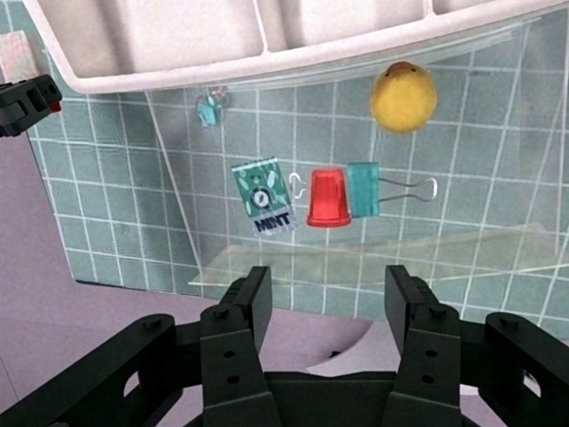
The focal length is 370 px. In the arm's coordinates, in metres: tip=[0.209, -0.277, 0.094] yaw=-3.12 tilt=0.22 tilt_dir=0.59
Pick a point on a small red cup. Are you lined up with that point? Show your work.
Small red cup: at (326, 208)
Where the gripper would land: (353, 214)
Offset right in the picture ≈ -0.015 m
Offset up in the picture ≈ 0.008 m
Picture right, in the arm's axes = (cos(yaw), sin(yaw)) = (cos(-3.12), sin(-3.12)) = (-1.000, -0.022)
Picture up, in the arm's axes = (-sin(yaw), cos(yaw)) = (0.022, -1.000)
Move = offset right * picture right + offset up * picture up = -0.015 * (-1.000, -0.022) + 0.008 * (0.022, -1.000) = (0.015, -0.008) m
Target = tip + move = (0.209, -0.277) + (0.015, -0.008) = (0.224, -0.285) m
Distance to move = sqrt(0.015^2 + (-0.008)^2) = 0.017 m
Lined up (within 0.02 m)? 0.017 < 0.02, so yes
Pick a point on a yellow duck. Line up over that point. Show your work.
Yellow duck: at (405, 100)
Where the gripper would land: (353, 214)
Offset right in the picture ≈ 0.028 m
Offset up in the picture ≈ 0.070 m
Picture right, in the arm's axes = (cos(yaw), sin(yaw)) = (cos(-3.12), sin(-3.12)) = (-1.000, -0.022)
Picture up, in the arm's axes = (-sin(yaw), cos(yaw)) = (0.022, -1.000)
Move = offset right * picture right + offset up * picture up = 0.028 * (-1.000, -0.022) + 0.070 * (0.022, -1.000) = (-0.026, -0.071) m
Target = tip + move = (0.209, -0.277) + (-0.026, -0.071) = (0.183, -0.348) m
Distance to move = sqrt((-0.026)^2 + (-0.071)^2) = 0.076 m
Already lined up (within 0.02 m)? 0.076 >= 0.02, so no
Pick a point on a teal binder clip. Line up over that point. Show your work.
Teal binder clip: at (361, 180)
Where the gripper would land: (353, 214)
Offset right in the picture ≈ 0.004 m
Offset up in the picture ≈ 0.022 m
Picture right, in the arm's axes = (cos(yaw), sin(yaw)) = (cos(-3.12), sin(-3.12)) = (-1.000, -0.022)
Picture up, in the arm's axes = (-sin(yaw), cos(yaw)) = (0.022, -1.000)
Move = offset right * picture right + offset up * picture up = 0.004 * (-1.000, -0.022) + 0.022 * (0.022, -1.000) = (-0.004, -0.022) m
Target = tip + move = (0.209, -0.277) + (-0.004, -0.022) = (0.205, -0.299) m
Distance to move = sqrt((-0.004)^2 + (-0.022)^2) = 0.022 m
Already lined up (within 0.02 m)? 0.022 >= 0.02, so no
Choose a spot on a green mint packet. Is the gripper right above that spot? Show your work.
Green mint packet: at (268, 209)
Where the gripper would land: (353, 214)
Offset right in the picture ≈ -0.058 m
Offset up in the picture ≈ 0.000 m
Picture right, in the arm's axes = (cos(yaw), sin(yaw)) = (cos(-3.12), sin(-3.12)) = (-1.000, -0.022)
Picture up, in the arm's axes = (-sin(yaw), cos(yaw)) = (0.022, -1.000)
Move = offset right * picture right + offset up * picture up = -0.058 * (-1.000, -0.022) + 0.000 * (0.022, -1.000) = (0.058, 0.001) m
Target = tip + move = (0.209, -0.277) + (0.058, 0.001) = (0.267, -0.276) m
Distance to move = sqrt(0.058^2 + 0.001^2) = 0.058 m
Lined up (within 0.02 m)? 0.058 >= 0.02, so no
